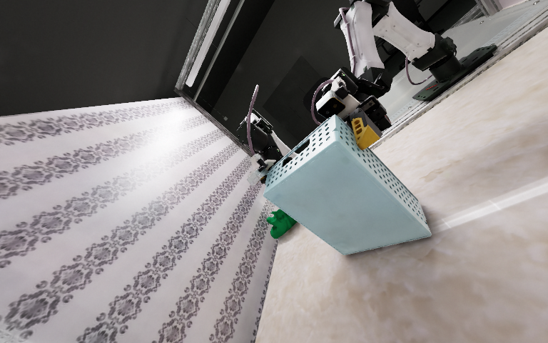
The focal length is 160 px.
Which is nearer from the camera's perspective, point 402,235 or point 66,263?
point 402,235

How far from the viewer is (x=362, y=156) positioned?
269mm

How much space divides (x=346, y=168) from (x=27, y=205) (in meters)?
0.719

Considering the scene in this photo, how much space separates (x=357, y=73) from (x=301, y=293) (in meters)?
0.606

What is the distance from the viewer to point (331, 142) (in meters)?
0.241

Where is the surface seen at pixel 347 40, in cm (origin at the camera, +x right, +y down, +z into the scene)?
(20.0, -35.4, 43.8)

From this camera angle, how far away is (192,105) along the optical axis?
3.536 ft

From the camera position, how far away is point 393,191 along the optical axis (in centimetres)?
28.1

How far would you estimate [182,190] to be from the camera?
67.0 cm

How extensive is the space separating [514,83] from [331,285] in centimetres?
64.1

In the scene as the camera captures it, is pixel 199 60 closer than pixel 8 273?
No

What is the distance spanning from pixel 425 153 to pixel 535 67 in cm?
27.0

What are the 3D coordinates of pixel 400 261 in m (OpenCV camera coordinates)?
(0.246, 0.174, 0.315)

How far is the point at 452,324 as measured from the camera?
0.219 m

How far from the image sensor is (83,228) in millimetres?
423

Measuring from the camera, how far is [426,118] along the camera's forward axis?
20.87 inches
